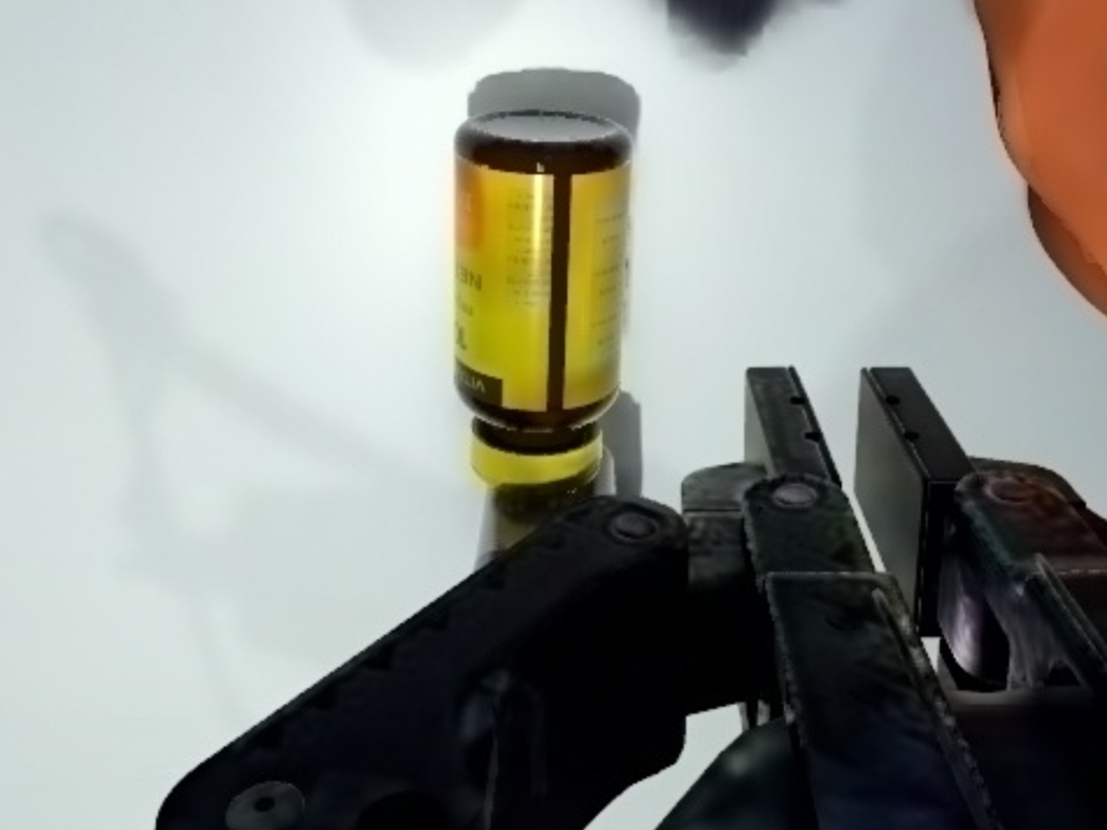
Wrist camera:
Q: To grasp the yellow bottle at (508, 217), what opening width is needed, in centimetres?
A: 4.8cm
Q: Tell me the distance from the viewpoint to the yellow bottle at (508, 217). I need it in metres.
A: 0.305m
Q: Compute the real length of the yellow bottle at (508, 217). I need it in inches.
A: 3.9in
